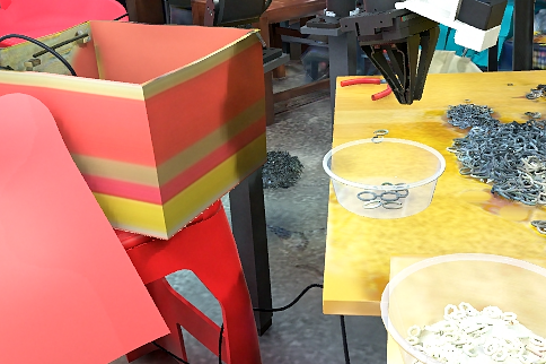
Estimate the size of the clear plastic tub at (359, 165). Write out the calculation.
Real span: about 9.8 cm
Opposite edges: (330, 178), (437, 178)
Span in the image = 437 - 330 = 107 px
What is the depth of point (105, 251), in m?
0.669
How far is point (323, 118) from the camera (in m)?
2.263
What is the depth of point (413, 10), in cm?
60.6
